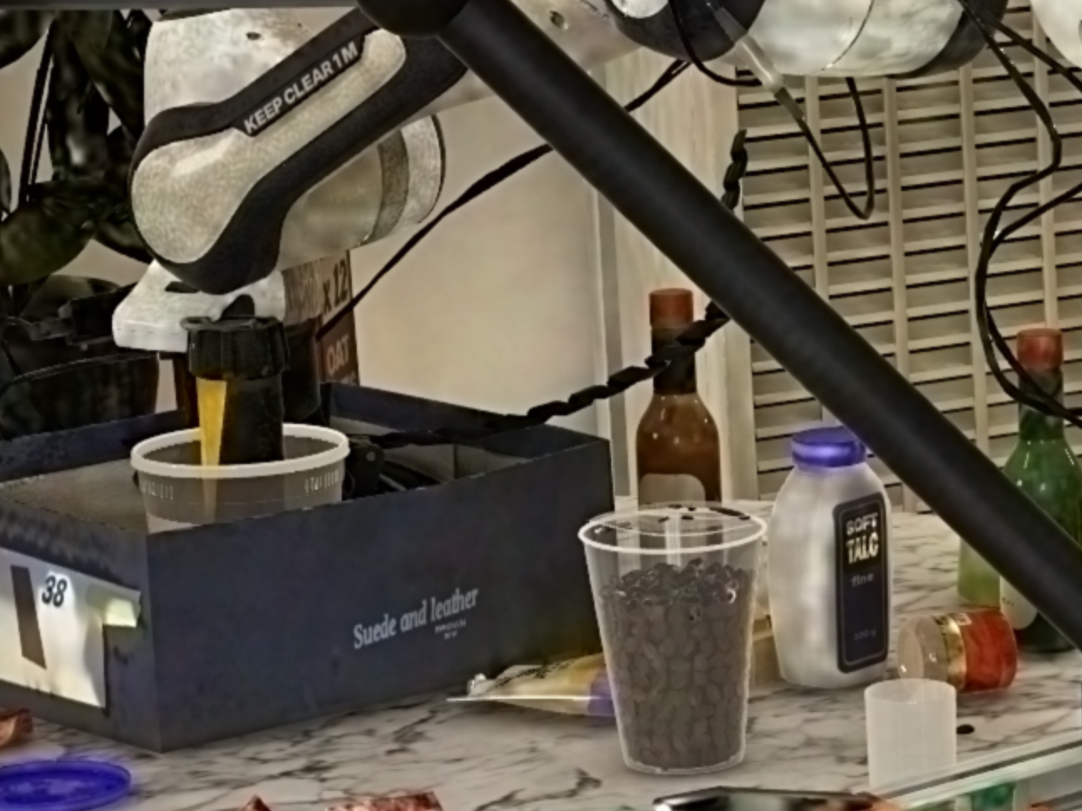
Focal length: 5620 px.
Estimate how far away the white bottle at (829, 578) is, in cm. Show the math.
Actual size ≈ 11.9 cm
Opposite edges: (829, 467), (829, 688)
Apparent size = 688 − 467 = 221 px
Distance from the camera = focal length × actual size / apparent size = 5620 × 11.9 / 221 = 302.6 cm
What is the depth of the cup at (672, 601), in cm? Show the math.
Actual size ≈ 14.4 cm
Opposite edges: (672, 501), (672, 773)
Apparent size = 773 − 501 = 272 px
Distance from the camera = focal length × actual size / apparent size = 5620 × 14.4 / 272 = 297.5 cm
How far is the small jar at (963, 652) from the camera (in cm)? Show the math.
Actual size ≈ 5.9 cm
Opposite edges: (896, 659), (1001, 649)
Apparent size = √((1001 − 896)² + (659 − 649)²) = 105 px
Distance from the camera = focal length × actual size / apparent size = 5620 × 5.9 / 105 = 315.8 cm
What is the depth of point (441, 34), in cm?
199.8
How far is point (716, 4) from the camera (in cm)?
261.8
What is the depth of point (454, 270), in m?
4.171
